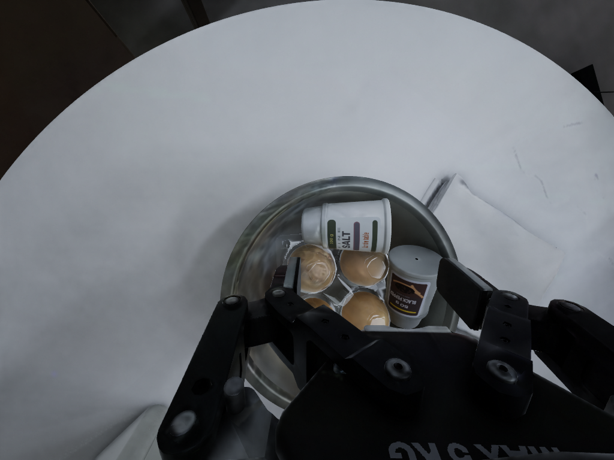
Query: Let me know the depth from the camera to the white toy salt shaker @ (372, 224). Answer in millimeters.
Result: Along the camera's viewing axis, the white toy salt shaker @ (372, 224) is 187mm out.
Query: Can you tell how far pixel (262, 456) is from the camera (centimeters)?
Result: Pixel (262, 456) is at a depth of 5.7cm.
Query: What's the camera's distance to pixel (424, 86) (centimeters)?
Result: Looking through the camera, pixel (424, 86) is about 27.7cm away.
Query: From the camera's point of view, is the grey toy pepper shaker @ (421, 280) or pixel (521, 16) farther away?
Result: Between pixel (521, 16) and the grey toy pepper shaker @ (421, 280), the more distant from the lens is pixel (521, 16).
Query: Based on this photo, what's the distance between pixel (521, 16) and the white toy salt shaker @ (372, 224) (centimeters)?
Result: The direct distance between pixel (521, 16) and the white toy salt shaker @ (372, 224) works out to 152.5cm.
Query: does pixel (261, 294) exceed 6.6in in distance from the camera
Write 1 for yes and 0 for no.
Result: 1
